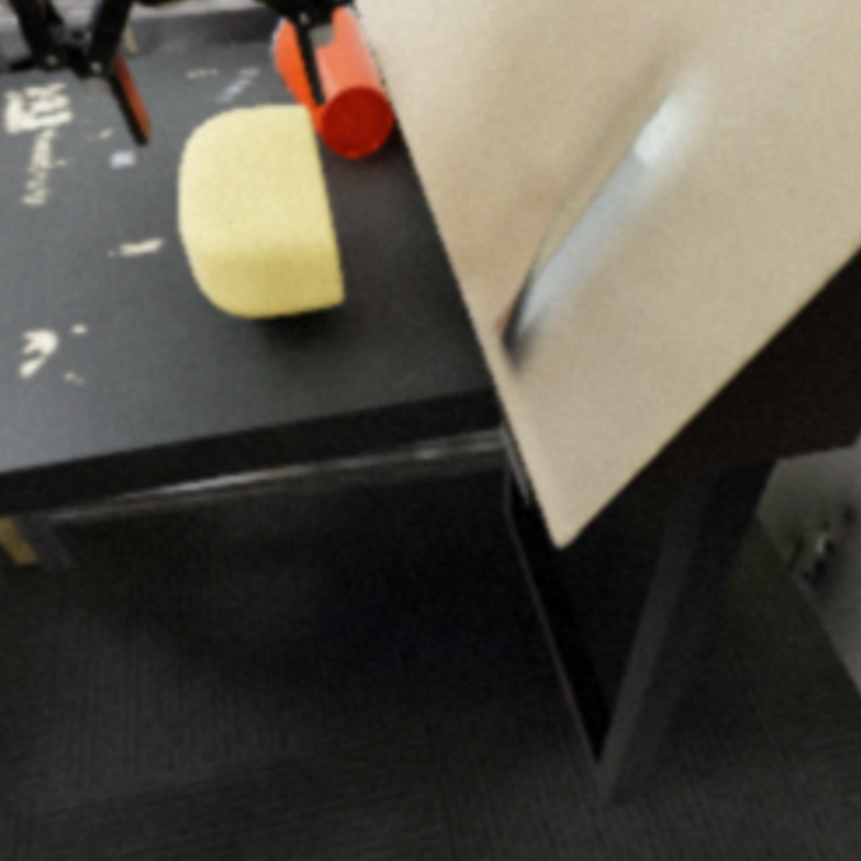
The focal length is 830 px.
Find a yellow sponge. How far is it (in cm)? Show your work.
Location: (271, 260)
Endpoints: (182, 228), (326, 199)
Size in pixels = √((326 - 182)² + (228 - 199)²) = 147 px
Physical size ≈ 7.5 cm
Depth = focal length · physical size / size in pixels = 830 · 7.5 / 147 = 42.3 cm
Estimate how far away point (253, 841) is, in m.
1.039
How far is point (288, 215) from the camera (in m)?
0.419
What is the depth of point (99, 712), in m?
1.158
